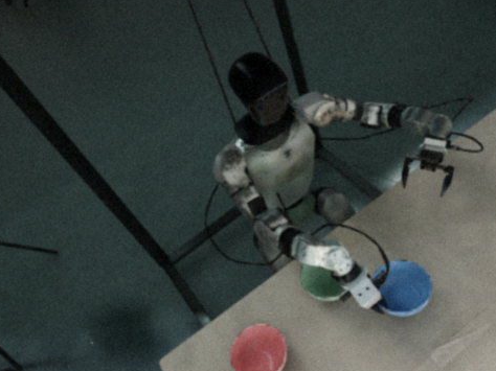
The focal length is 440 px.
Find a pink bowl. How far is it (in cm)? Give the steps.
Position in the image: (264, 346)
Edge pixels: (230, 353), (286, 353)
Span in the image = 286 − 230 = 56 px
Physical span ≈ 13.0 cm
Distance from the camera = focal length × physical span / span in the image = 440 × 13.0 / 56 = 102.1 cm
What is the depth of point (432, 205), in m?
1.180
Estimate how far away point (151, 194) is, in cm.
270.7
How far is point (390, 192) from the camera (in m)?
1.245
